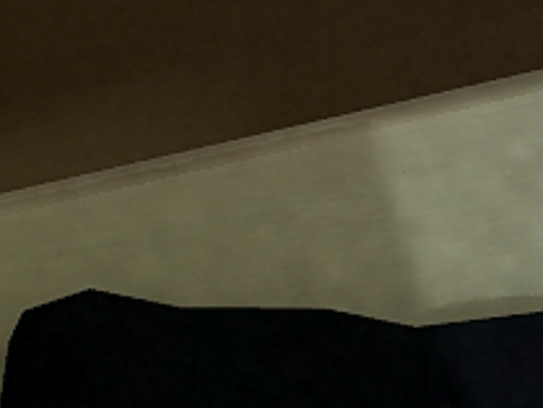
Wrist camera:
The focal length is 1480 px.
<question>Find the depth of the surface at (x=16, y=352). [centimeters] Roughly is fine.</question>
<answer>Approx. 16 centimeters.</answer>
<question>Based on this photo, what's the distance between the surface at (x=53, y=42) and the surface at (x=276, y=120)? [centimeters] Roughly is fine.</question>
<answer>Approx. 19 centimeters.</answer>
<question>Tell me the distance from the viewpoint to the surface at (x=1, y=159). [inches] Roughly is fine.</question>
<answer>Approx. 43 inches.</answer>
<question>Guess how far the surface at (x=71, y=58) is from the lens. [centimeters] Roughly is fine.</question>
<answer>Approx. 113 centimeters.</answer>
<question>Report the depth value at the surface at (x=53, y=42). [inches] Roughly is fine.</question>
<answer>Approx. 45 inches.</answer>
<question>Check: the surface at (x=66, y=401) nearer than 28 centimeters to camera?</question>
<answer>Yes.</answer>
